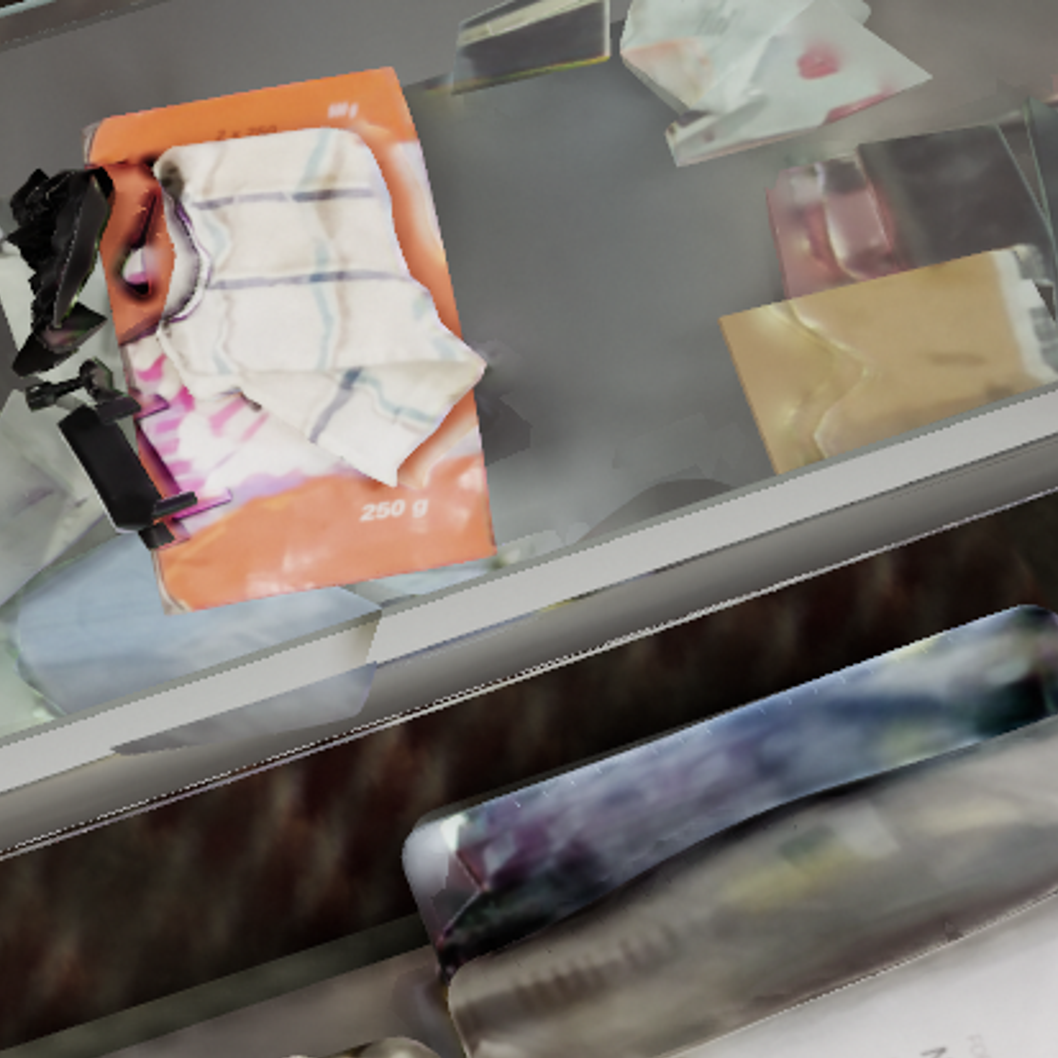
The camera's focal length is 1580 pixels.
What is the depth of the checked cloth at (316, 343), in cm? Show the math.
True size: about 25.6 cm
Edges: (207, 141), (394, 486)
Size in the image = sqrt((394 - 207)^2 + (486 - 141)^2) = 392 px
Distance = focal length * true size / size in the image = 1580 * 25.6 / 392 = 103.2 cm
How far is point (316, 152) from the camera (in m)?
1.019
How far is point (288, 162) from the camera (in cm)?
101.8
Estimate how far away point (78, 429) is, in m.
1.002
